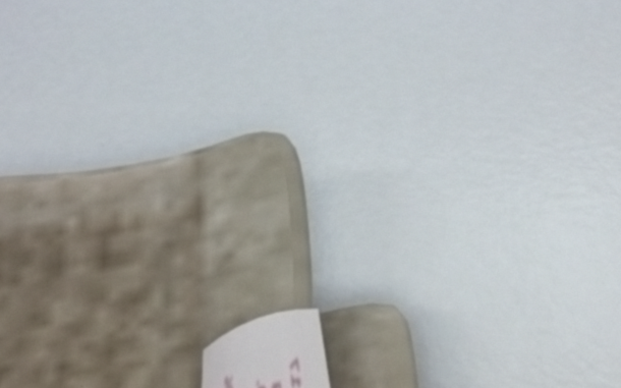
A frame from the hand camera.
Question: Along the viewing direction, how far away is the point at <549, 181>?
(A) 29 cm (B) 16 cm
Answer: (B)

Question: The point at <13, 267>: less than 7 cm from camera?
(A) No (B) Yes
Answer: (A)

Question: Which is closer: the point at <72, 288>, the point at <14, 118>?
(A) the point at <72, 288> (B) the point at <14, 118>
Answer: (A)

